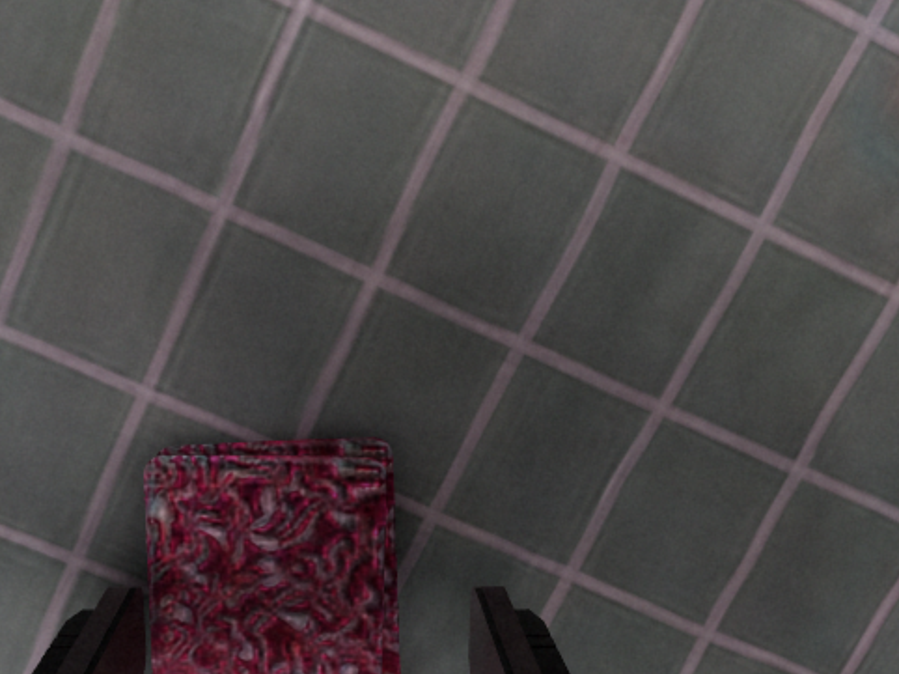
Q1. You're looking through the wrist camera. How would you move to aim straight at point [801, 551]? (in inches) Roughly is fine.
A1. right by 5, up by 0

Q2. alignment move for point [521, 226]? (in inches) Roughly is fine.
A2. right by 2, up by 3

